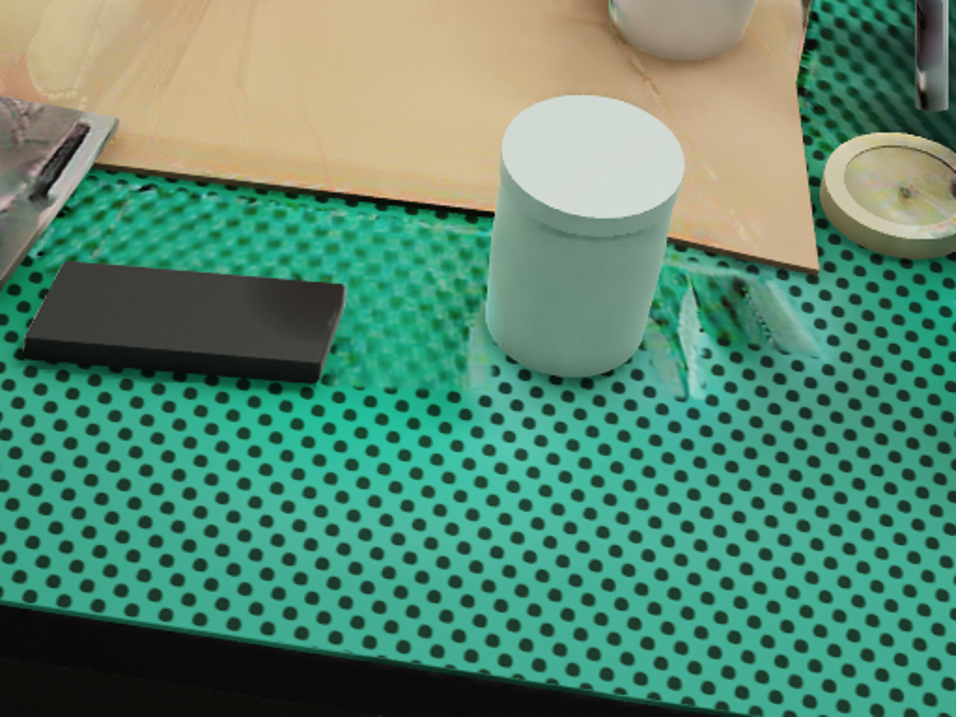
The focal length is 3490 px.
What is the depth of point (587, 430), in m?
1.991
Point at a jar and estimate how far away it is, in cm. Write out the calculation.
Pixel: (577, 200)
Edge pixels: (549, 375), (605, 97)
Size in pixels = √((605 - 549)² + (375 - 97)²) = 284 px
Actual size ≈ 16.3 cm
Distance from the camera = focal length × actual size / size in pixels = 3490 × 16.3 / 284 = 200.3 cm
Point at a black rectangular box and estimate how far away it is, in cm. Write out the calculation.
Pixel: (168, 305)
Edge pixels: (39, 309), (334, 334)
Size in pixels = √((334 - 39)² + (334 - 309)²) = 296 px
Actual size ≈ 16.8 cm
Distance from the camera = focal length × actual size / size in pixels = 3490 × 16.8 / 296 = 198.1 cm
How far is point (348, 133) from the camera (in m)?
2.143
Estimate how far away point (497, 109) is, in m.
2.174
